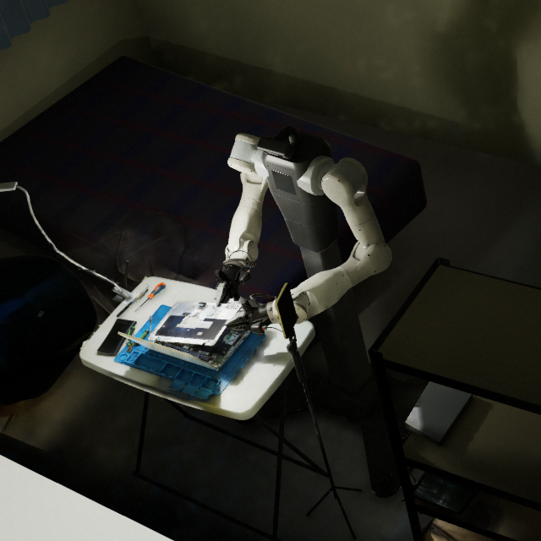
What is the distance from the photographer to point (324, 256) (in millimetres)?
4571

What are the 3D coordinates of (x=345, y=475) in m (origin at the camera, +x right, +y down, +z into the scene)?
(0.278, 0.762, 4.884)

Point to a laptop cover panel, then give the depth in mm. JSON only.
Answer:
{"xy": [186, 322], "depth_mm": 4525}

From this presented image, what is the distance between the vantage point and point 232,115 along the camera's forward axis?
599.1 centimetres

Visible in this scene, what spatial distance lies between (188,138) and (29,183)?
745mm

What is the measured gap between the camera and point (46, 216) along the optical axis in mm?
5713

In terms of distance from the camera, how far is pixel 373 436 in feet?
16.16

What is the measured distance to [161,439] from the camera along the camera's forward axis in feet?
17.11

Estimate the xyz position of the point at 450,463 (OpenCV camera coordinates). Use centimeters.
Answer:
(53.9, 57.9, 394.2)

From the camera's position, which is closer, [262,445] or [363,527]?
[363,527]

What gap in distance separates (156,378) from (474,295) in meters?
1.21

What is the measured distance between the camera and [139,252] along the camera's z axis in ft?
17.33

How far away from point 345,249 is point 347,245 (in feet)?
0.07

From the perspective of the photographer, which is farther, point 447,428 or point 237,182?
point 237,182

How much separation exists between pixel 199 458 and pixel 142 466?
0.23 metres

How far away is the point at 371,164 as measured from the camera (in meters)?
5.50

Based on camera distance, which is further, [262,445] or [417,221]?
[417,221]

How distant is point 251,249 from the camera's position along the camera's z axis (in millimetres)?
4640

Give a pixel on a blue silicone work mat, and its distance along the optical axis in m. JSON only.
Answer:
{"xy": [171, 368], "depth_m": 4.486}
